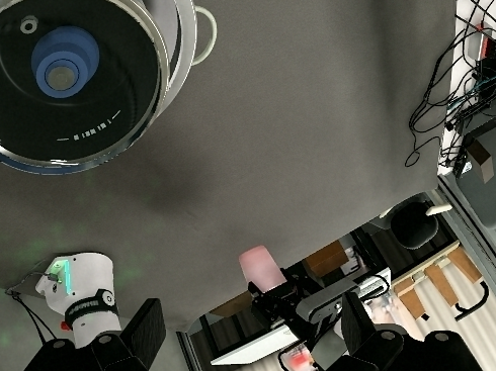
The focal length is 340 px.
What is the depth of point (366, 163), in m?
0.896
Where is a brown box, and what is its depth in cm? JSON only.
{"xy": [485, 171], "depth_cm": 103.4}
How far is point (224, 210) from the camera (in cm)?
79.6
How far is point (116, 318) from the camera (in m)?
0.654
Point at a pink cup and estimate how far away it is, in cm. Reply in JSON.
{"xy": [254, 260], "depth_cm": 63.6}
